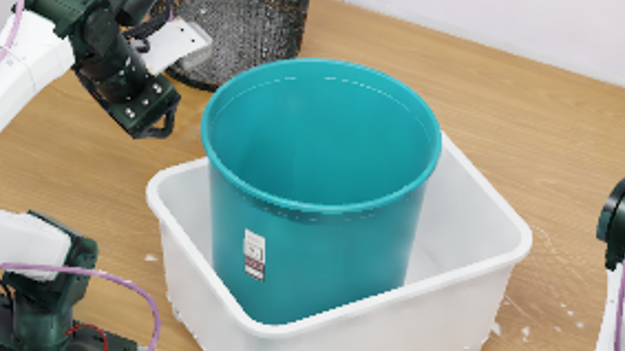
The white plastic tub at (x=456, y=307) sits 2.5m from the camera.
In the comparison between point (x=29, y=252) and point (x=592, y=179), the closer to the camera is point (x=29, y=252).
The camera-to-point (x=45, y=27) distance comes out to 2.3m.
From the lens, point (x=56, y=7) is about 2.3m away.
